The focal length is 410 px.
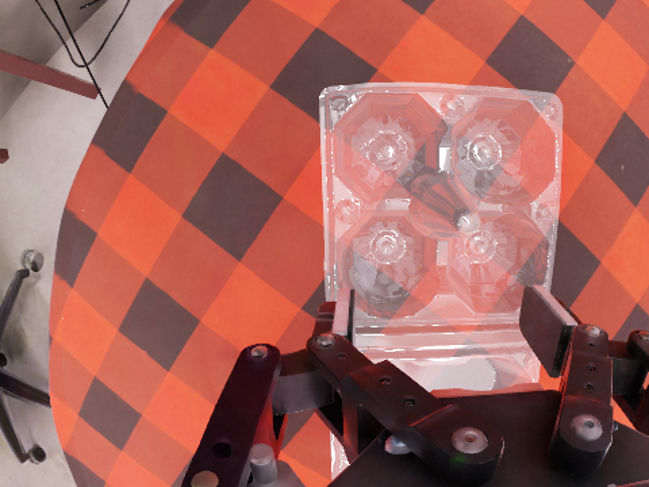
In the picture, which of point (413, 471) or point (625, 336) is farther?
point (625, 336)

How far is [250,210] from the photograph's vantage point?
0.687 ft

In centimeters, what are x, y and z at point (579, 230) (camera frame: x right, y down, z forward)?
(13.9, -0.9, 19.6)

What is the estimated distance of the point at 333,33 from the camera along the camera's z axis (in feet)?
0.644

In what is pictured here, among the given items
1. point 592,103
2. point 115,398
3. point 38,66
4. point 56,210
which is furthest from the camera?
point 56,210

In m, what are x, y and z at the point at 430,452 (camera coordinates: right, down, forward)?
(0.020, 0.039, 0.069)

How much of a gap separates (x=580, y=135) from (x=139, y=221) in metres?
0.247

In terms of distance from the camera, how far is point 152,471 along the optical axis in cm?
23.4

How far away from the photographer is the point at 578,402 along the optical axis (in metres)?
0.073

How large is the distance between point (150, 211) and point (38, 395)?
3.683ft

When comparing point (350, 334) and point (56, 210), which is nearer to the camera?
point (350, 334)

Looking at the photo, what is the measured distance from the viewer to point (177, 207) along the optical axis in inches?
8.36

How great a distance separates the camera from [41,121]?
977 mm

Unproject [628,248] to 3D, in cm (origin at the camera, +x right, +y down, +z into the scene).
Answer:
(17.5, 0.0, 19.4)

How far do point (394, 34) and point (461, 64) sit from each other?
38 mm

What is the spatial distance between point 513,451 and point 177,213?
7.61 inches

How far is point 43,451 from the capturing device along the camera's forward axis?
3.604 ft

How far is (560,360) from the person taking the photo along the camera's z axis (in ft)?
0.401

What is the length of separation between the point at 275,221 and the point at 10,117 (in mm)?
1289

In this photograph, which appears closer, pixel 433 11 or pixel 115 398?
pixel 433 11

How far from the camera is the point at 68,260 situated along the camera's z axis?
222mm

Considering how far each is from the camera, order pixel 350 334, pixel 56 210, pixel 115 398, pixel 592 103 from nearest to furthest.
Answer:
1. pixel 350 334
2. pixel 592 103
3. pixel 115 398
4. pixel 56 210

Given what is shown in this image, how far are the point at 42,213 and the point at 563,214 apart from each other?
124.6 cm
